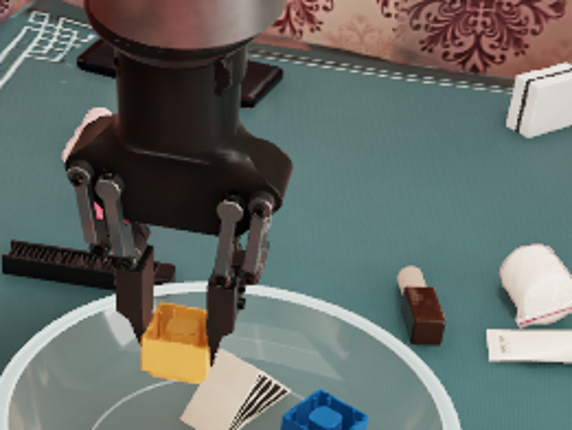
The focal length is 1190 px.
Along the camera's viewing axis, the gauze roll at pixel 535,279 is 719 millimetres out.
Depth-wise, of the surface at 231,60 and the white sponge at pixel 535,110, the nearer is the surface at 231,60.
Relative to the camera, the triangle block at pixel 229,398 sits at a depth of 613 millimetres.
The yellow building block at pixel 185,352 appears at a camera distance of 552 millimetres.
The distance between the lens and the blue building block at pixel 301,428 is 587 millimetres.
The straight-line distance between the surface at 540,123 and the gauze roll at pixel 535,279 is 277 millimetres.
